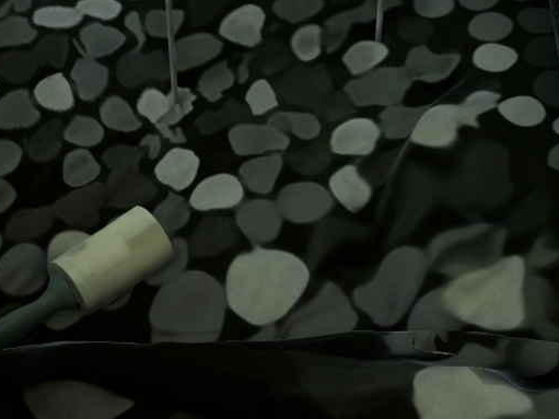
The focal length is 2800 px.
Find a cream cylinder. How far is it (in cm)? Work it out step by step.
Pixel: (99, 275)
Edge pixels: (54, 259), (90, 313)
Size in the image = √((90 − 54)² + (313 − 259)²) = 65 px
Physical size ≈ 6.0 cm
Depth = focal length × physical size / size in the image = 2800 × 6.0 / 65 = 258.5 cm
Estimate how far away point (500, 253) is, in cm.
259.5
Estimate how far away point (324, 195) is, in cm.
265.8
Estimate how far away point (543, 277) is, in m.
2.547
